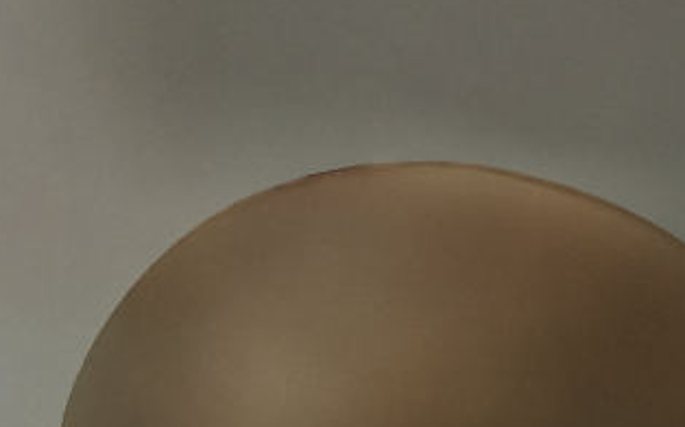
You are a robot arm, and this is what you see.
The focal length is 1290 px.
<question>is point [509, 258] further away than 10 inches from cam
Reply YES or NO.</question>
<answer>NO.</answer>
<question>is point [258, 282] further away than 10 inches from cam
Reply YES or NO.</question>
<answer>NO.</answer>
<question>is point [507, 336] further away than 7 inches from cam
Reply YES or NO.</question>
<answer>NO.</answer>
